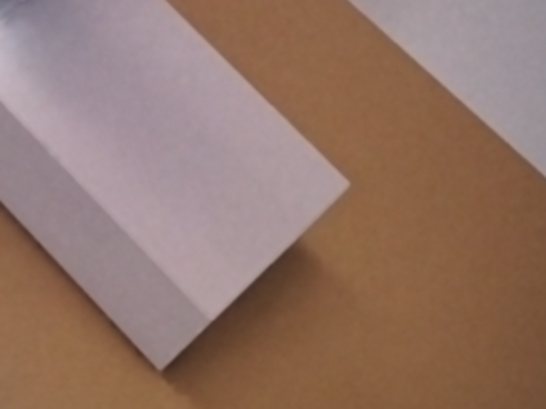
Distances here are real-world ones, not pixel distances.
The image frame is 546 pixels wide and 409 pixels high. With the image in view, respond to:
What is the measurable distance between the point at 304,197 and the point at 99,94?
0.159 meters

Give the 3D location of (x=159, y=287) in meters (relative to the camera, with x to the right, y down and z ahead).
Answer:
(-0.074, 0.055, 0.734)

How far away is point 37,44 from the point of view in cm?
75.5

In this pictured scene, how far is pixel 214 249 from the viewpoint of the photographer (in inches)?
29.13

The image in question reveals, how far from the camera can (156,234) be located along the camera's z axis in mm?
727

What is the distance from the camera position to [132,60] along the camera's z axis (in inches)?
30.78

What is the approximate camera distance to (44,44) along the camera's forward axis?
0.758 meters

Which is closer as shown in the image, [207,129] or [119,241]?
[119,241]

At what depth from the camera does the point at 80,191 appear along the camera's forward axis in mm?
726

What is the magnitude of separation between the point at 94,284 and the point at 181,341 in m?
0.080

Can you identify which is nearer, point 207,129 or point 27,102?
point 27,102

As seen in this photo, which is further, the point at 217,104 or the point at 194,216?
the point at 217,104

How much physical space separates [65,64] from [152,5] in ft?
0.298

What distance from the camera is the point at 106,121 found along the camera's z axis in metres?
0.750

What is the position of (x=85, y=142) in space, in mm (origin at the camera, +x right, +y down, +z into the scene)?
(-124, -41, 736)

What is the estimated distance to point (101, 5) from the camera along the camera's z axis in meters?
0.792

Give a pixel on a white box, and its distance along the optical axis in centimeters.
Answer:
[171,207], 74.1 centimeters

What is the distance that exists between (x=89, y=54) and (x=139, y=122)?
61mm
